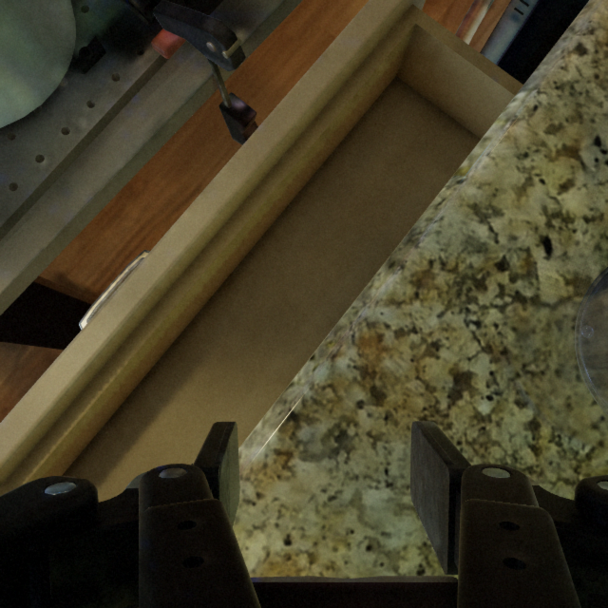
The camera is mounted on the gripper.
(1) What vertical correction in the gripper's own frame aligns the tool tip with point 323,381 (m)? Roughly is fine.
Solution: 0.01 m down
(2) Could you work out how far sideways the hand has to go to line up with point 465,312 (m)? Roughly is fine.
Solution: 0.09 m right
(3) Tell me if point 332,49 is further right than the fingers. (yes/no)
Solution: Yes
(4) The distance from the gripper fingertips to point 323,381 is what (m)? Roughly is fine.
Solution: 0.14 m
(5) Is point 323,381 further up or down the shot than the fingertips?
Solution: Up
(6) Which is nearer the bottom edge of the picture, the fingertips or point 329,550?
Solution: Point 329,550
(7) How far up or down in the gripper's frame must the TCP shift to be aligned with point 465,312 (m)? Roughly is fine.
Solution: 0.03 m up
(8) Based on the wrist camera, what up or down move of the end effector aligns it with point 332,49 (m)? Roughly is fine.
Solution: 0.21 m up
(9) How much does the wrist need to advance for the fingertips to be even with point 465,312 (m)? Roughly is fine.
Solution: 0.16 m
